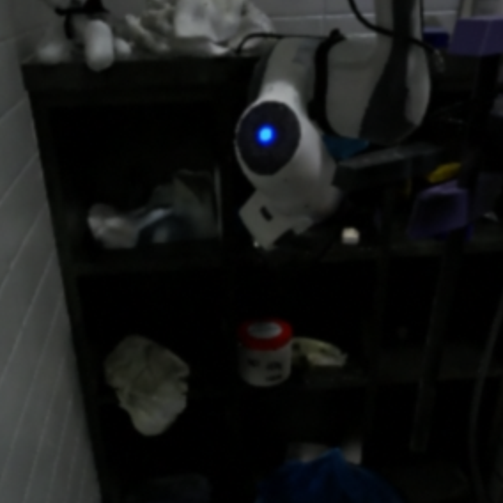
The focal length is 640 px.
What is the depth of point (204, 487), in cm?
123.8
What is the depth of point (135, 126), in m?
1.102
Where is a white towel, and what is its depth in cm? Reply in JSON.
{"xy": [195, 20], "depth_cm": 85.8}
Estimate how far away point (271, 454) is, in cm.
146.6
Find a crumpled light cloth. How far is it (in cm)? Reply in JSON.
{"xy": [153, 388], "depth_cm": 113.0}
